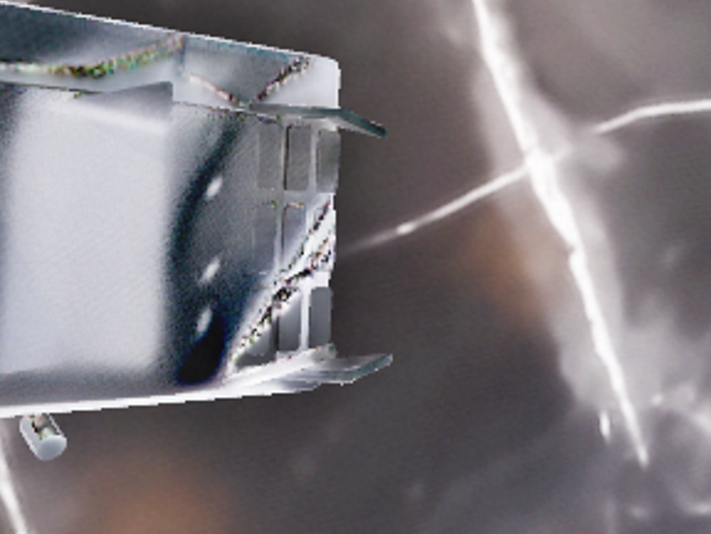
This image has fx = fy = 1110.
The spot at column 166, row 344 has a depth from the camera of 23.8 centimetres.
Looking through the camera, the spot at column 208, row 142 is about 24.4 centimetres away.
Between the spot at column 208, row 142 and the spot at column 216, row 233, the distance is 2.1 centimetres.
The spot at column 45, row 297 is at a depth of 21.8 centimetres.
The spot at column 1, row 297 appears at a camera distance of 21.1 centimetres.
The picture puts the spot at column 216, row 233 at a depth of 24.8 centimetres.
